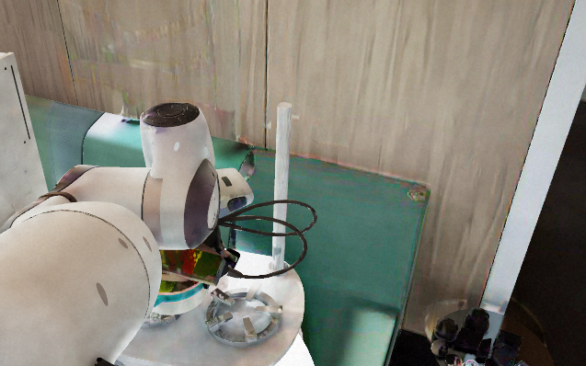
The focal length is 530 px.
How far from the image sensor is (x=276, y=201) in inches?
26.63

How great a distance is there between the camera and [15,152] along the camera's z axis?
996 mm

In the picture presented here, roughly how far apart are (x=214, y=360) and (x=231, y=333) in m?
0.062

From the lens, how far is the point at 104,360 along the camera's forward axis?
288mm

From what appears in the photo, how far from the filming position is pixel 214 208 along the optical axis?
0.632 m

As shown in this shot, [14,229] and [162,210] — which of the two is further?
[162,210]

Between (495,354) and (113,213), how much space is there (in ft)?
6.022

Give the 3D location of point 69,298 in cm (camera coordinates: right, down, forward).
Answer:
(-11.7, 6.1, 27.6)

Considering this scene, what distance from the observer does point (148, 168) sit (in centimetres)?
60.7

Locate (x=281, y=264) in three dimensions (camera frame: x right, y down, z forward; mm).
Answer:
(-22, 160, 1034)

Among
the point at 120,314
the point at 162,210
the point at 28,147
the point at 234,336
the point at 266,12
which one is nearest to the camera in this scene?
the point at 120,314

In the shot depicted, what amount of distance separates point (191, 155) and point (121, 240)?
0.270m

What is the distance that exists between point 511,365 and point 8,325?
1921mm

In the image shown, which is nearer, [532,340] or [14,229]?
[14,229]

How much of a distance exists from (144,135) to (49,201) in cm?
15.3

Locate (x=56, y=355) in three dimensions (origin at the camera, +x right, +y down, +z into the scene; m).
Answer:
(-0.119, 0.087, 0.264)

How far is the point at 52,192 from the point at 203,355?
443 mm

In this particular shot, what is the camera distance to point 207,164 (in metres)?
0.628

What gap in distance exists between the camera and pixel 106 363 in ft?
0.951

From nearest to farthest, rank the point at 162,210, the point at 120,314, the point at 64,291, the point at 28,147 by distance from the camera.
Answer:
1. the point at 64,291
2. the point at 120,314
3. the point at 162,210
4. the point at 28,147

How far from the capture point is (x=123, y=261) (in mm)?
333

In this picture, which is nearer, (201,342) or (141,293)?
(141,293)

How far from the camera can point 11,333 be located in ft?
0.837
